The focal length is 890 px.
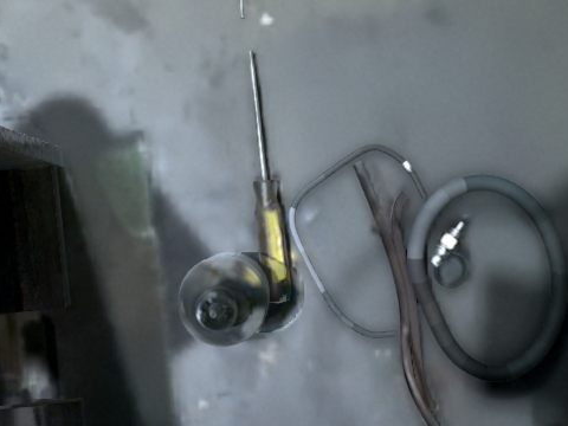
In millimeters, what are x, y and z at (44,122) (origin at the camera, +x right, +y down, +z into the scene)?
(-186, -70, 690)

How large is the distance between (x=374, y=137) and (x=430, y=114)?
0.048 meters

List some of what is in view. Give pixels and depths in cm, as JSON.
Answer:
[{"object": "long brown strip", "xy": [401, 256], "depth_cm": 68.2}, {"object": "dark grey ring", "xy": [452, 269], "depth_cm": 68.8}, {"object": "yellow handled screwdriver", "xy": [271, 218], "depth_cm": 67.0}, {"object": "thin grey cable", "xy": [316, 279], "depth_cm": 68.5}, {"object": "long brownish strips", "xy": [407, 356], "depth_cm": 68.1}]

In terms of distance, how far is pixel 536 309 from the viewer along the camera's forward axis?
692mm

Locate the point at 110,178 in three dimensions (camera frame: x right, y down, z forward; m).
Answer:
(-0.135, -0.027, 0.690)

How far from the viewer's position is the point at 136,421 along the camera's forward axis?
0.687m

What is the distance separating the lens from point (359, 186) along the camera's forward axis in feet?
2.271

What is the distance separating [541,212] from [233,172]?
24.0 centimetres

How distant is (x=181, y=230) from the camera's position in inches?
27.16

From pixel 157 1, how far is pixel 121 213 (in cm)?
16.8

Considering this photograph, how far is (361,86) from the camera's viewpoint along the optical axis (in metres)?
0.694

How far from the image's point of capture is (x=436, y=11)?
2.282ft

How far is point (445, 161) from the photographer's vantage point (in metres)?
0.693

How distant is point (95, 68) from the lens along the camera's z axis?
69.2cm

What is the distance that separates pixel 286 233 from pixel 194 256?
7.4 centimetres
